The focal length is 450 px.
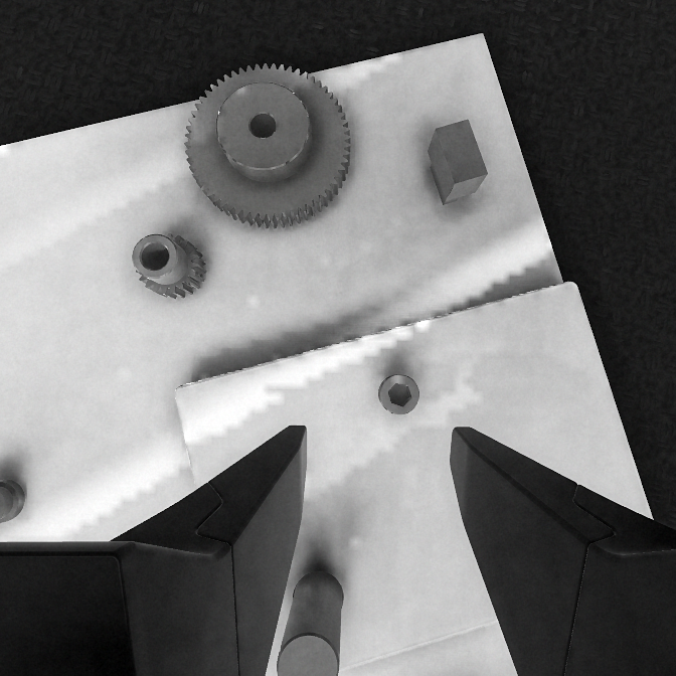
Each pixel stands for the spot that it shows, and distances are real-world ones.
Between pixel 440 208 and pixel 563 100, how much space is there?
7.7cm

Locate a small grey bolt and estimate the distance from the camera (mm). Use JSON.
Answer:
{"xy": [394, 396], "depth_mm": 148}

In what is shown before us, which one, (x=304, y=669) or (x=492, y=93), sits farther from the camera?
(x=492, y=93)

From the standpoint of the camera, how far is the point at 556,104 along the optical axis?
0.613 ft

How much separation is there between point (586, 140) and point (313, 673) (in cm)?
21.5

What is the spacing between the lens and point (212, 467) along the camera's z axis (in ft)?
0.52

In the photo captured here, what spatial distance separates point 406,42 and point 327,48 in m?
0.04

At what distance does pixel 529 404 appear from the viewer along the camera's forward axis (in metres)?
0.16

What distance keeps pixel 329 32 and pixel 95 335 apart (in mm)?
159

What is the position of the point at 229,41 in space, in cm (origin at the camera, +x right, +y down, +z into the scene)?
(-4.6, -12.8, 19.3)

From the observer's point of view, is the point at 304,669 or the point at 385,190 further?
the point at 385,190

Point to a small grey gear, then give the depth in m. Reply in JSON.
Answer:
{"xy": [165, 256], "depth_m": 0.173}

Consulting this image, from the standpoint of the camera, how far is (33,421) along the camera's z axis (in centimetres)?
17.5

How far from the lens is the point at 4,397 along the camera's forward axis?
0.18 metres

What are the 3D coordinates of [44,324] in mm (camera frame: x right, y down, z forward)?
(-111, -6, 178)

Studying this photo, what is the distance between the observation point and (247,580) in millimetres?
63

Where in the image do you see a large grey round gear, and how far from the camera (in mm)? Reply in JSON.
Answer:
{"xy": [280, 122], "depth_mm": 161}

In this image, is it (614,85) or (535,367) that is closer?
(535,367)

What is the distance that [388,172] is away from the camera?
18.0cm

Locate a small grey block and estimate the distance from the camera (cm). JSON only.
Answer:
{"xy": [456, 180], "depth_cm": 15.2}

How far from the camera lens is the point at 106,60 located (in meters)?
0.19
